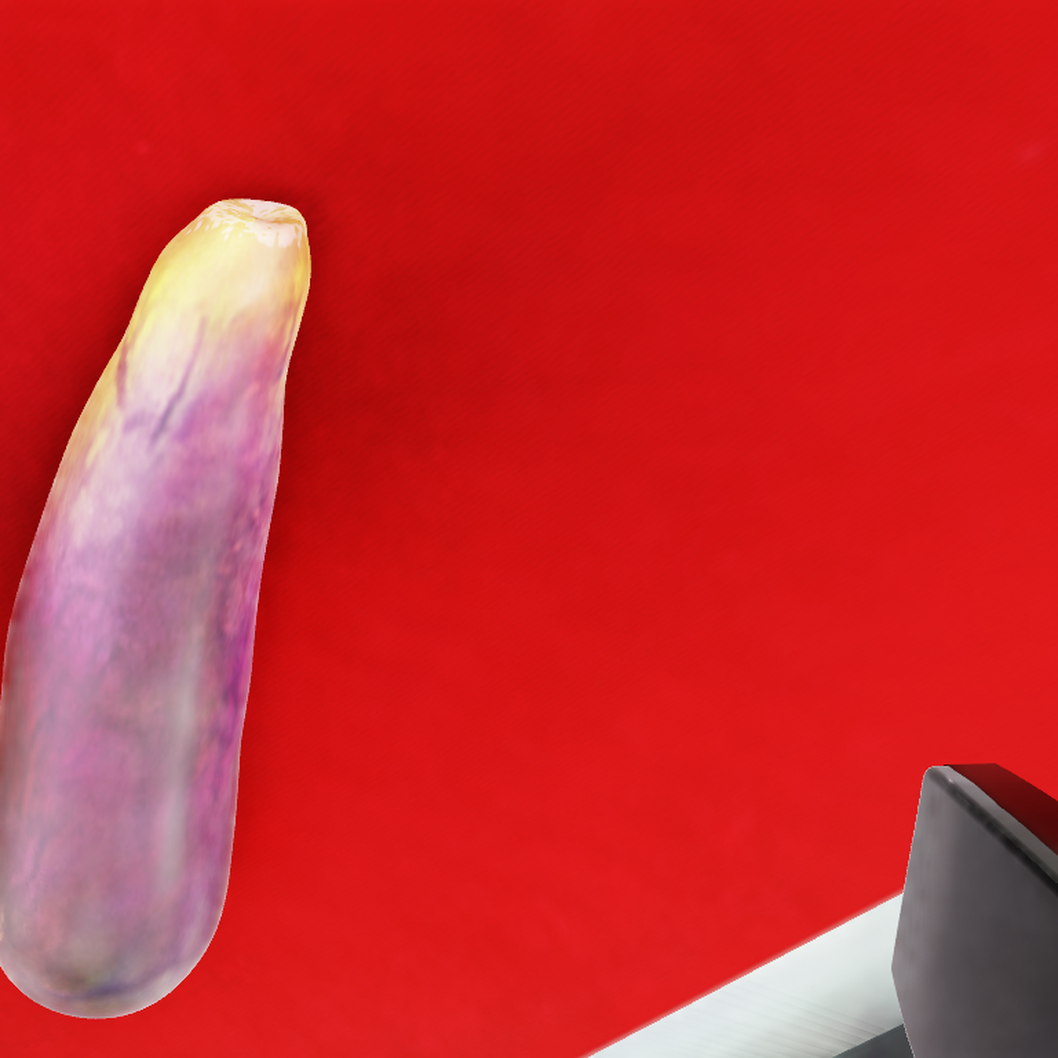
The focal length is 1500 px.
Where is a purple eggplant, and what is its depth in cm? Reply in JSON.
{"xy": [166, 452], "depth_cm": 21.4}
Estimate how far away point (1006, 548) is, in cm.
26.0
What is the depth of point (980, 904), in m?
0.106
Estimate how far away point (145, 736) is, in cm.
23.6
